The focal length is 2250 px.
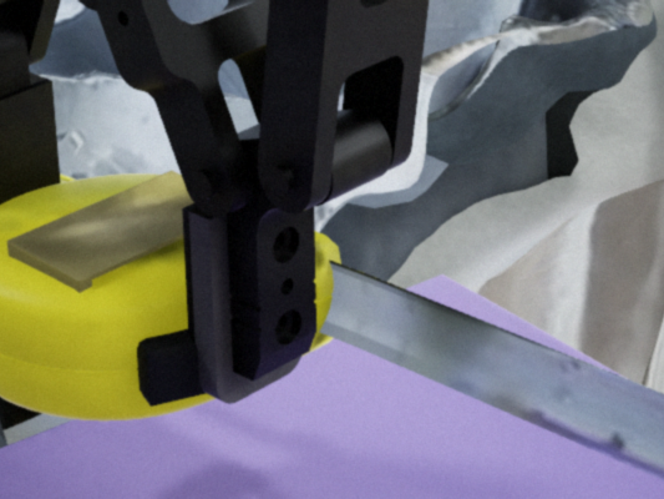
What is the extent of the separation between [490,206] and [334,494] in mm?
218

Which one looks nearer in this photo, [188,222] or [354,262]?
[188,222]

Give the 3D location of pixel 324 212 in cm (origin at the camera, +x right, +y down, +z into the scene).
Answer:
(-0.2, -0.9, 56.4)

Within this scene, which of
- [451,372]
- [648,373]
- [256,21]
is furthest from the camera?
[648,373]

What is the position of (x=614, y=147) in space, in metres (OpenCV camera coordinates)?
(0.084, -0.030, 0.672)

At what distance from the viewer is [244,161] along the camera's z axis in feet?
1.213

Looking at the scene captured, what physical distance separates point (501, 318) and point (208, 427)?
3.00 inches

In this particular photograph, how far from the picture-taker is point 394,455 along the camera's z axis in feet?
1.503

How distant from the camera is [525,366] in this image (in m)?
0.389

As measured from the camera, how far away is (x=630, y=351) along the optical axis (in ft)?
1.938

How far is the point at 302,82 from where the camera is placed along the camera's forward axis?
0.347 meters

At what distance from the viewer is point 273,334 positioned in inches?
15.25

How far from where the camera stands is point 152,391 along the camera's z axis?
0.392m

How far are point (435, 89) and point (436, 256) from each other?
0.072 m

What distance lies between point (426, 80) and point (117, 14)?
0.671 ft

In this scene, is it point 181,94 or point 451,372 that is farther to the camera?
point 451,372

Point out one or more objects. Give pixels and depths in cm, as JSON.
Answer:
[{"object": "dark grey fabric", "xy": [546, 71], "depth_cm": 58.9}, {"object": "yellow tape measure", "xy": [72, 313], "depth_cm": 39.0}]

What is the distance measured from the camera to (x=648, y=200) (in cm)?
61.0
